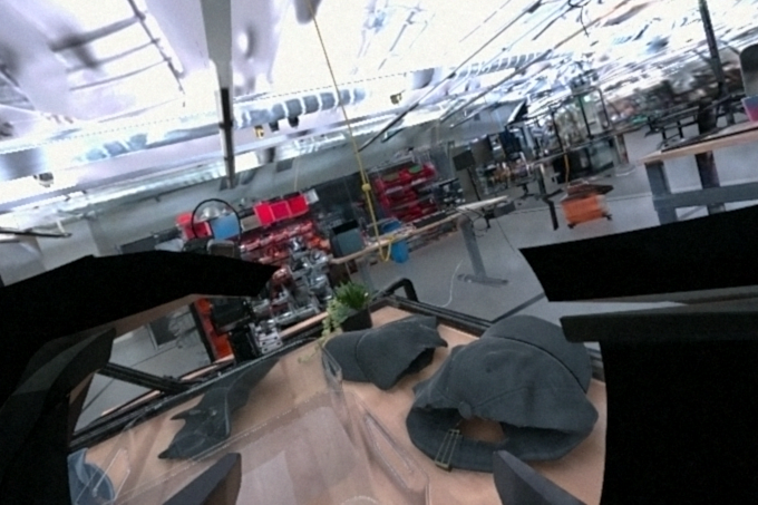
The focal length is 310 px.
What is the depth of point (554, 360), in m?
0.324
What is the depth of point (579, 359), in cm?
33.7
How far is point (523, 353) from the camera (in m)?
0.332
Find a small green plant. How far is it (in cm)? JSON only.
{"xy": [346, 314], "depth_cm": 64.5}
